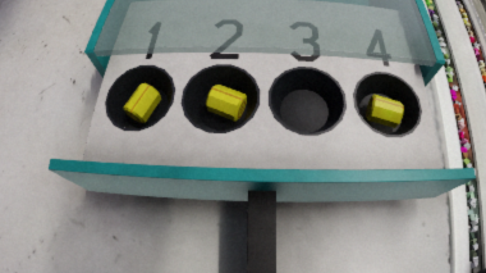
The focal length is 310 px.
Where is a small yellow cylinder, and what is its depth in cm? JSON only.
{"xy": [230, 105], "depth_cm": 10.8}
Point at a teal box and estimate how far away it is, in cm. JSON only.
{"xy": [316, 66], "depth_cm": 11.8}
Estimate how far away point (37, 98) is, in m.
0.137
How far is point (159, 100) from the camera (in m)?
0.114
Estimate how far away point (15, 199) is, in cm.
11.4
